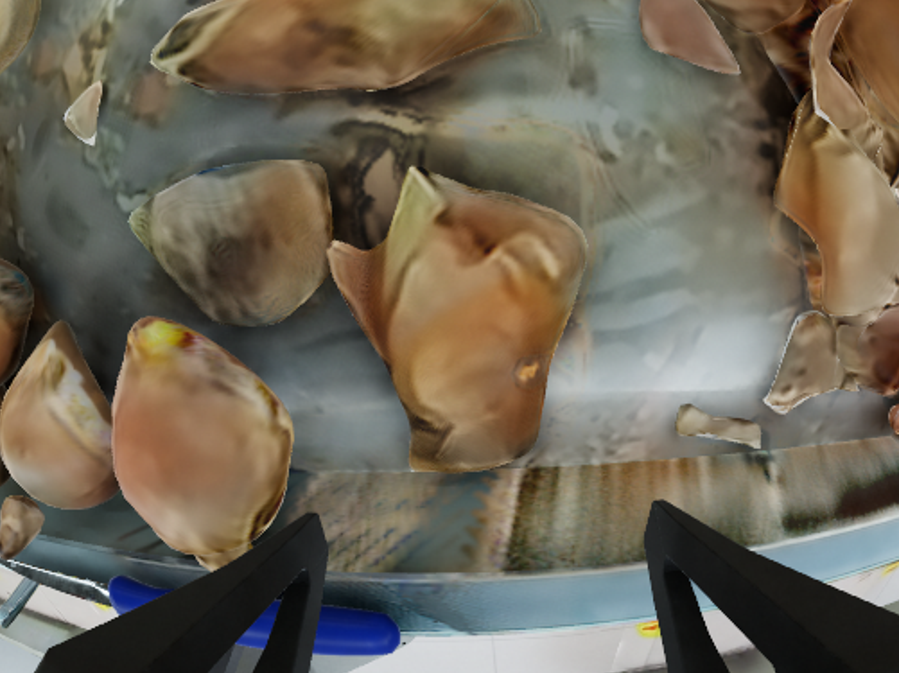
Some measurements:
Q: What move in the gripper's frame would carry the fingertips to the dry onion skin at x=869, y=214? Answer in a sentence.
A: In the gripper's own frame, the offset from the fingertips to the dry onion skin at x=869, y=214 is 6 in to the right, 3 in up and 2 in forward.
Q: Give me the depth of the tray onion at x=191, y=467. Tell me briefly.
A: 6 in, roughly.
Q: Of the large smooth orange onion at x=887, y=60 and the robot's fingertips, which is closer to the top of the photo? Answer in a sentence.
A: The large smooth orange onion at x=887, y=60 is closer to the top edge than the robot's fingertips.
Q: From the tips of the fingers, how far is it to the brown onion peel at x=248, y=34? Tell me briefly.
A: Close to 7 in.
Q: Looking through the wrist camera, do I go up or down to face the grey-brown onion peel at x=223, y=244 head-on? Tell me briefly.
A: Direction: up.
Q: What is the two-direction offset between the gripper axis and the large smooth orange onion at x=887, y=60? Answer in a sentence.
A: To center the large smooth orange onion at x=887, y=60 on the tool axis, the gripper moves 5 in to the right and 5 in up.
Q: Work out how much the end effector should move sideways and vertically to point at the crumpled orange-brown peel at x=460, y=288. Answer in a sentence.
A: Shift 0 in to the left and 2 in up.
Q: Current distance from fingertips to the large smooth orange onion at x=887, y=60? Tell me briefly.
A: About 8 in.
